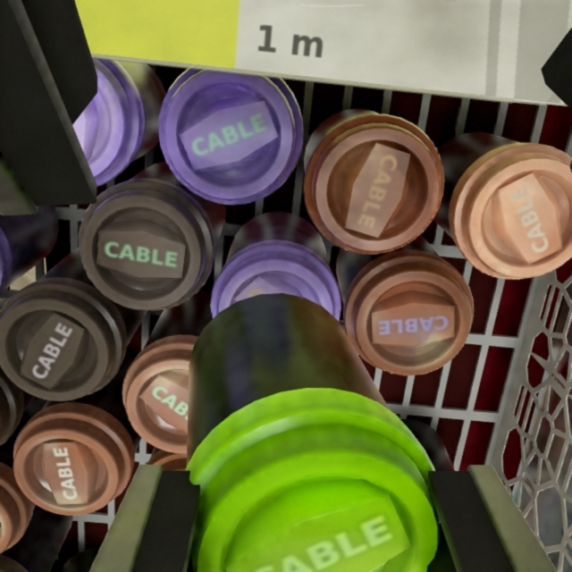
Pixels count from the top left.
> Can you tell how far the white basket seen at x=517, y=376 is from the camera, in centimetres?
31.1 centimetres.
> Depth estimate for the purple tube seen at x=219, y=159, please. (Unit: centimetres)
20.4 centimetres.
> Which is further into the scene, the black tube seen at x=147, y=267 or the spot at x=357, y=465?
The black tube seen at x=147, y=267.
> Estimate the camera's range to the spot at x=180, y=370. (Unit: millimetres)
237 millimetres.
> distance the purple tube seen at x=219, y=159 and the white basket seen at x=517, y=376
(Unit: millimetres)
203 millimetres.
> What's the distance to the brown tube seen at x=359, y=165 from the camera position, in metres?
0.206 metres.
